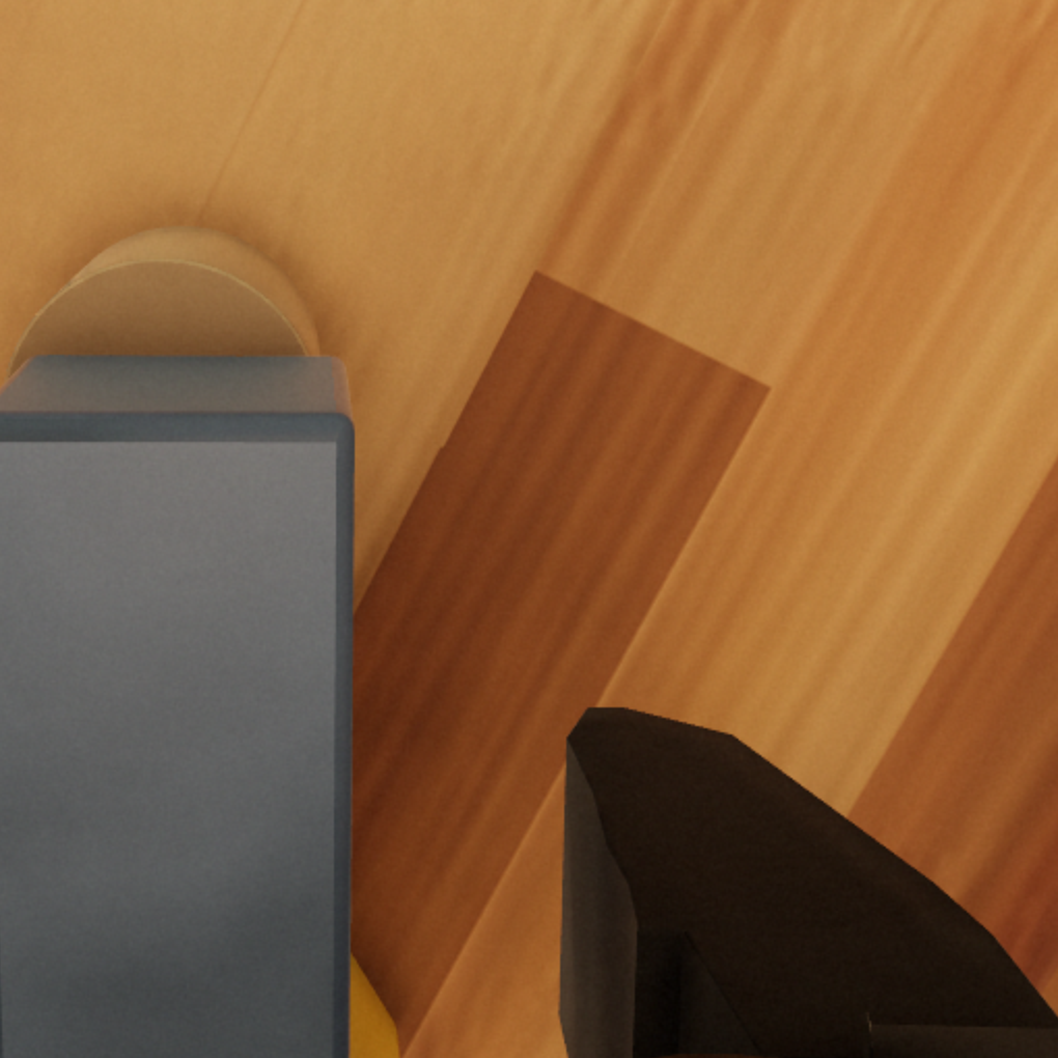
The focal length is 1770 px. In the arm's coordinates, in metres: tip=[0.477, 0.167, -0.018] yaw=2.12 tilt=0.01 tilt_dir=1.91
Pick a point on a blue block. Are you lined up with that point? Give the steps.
Blue block: pixel (148, 982)
Going straight down, the gripper lands at: (194, 815)
Offset right in the image ≈ -0.004 m
Offset up in the image ≈ -0.014 m
Image right, in the arm's axes = (cos(yaw), sin(yaw)) = (cos(2.12), sin(2.12)) = (-0.522, 0.853)
Image up, in the arm's axes = (-sin(yaw), cos(yaw)) = (-0.853, -0.522)
Move = offset right × image right + offset up × image up = -0.004 × (-0.522, 0.853) + (-0.014) × (-0.853, -0.522) = (0.014, 0.004) m
Target = tip + move = (0.477, 0.167) + (0.014, 0.004) = (0.491, 0.171) m
Length of the move = √(0.014² + 0.004²) = 0.015 m
Lined up (within 0.02 m)? 0.015 < 0.02, so yes
